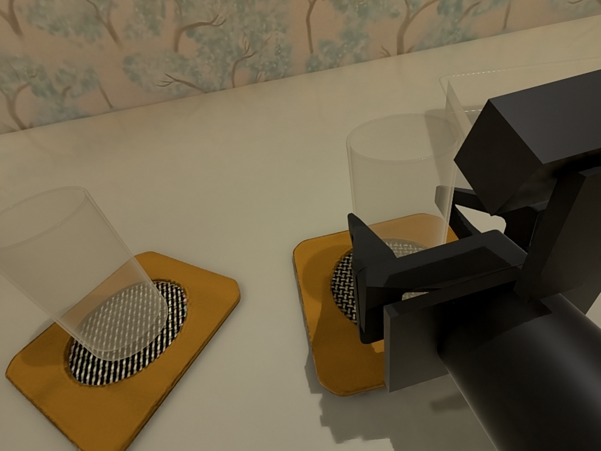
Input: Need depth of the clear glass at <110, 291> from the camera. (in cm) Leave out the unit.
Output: 20.1
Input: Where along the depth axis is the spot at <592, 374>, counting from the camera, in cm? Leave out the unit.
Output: 9.3
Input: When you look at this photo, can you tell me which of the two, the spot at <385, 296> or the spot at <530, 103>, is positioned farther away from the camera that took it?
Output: spot at <385, 296>
